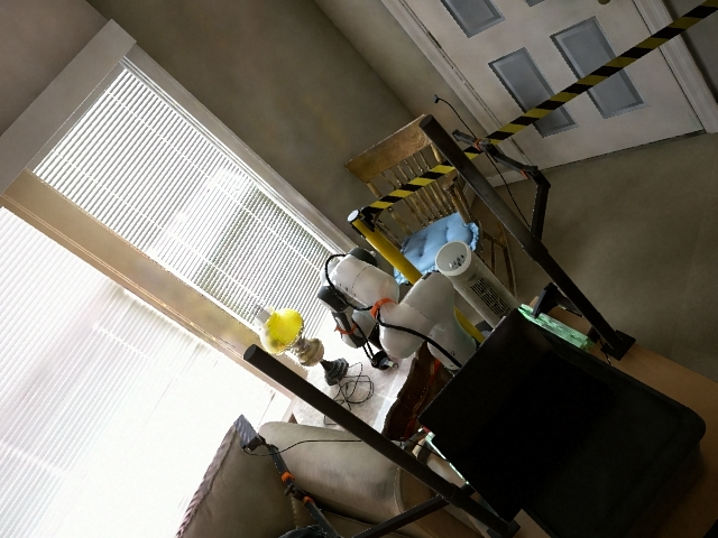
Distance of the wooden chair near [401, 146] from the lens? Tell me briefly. Roughly 9.9 ft from the viewpoint.
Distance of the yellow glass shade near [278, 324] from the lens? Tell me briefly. Roughly 7.9 ft from the viewpoint.
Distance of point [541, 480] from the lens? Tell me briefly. Roughly 4.0 ft from the viewpoint.
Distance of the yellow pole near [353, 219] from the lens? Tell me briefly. Roughly 7.8 ft from the viewpoint.
